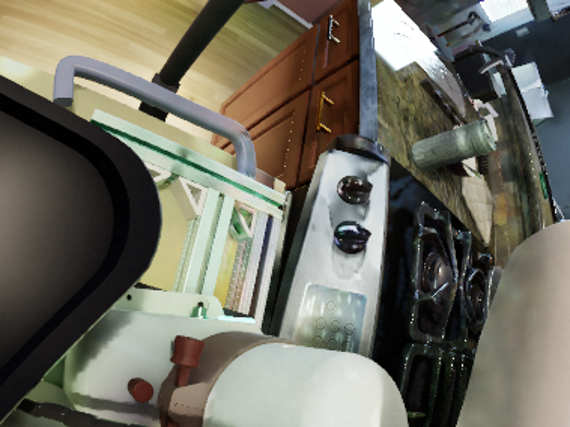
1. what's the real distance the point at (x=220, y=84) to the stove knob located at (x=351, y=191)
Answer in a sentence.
The vector from the point at (x=220, y=84) to the stove knob located at (x=351, y=191) has a length of 1.258m.
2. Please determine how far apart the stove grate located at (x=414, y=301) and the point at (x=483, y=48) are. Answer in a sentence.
The estimated distance from the point at (x=483, y=48) to the stove grate located at (x=414, y=301) is 0.974m.
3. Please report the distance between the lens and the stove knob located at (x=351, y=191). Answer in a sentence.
The camera is separated from the stove knob located at (x=351, y=191) by 0.492m.
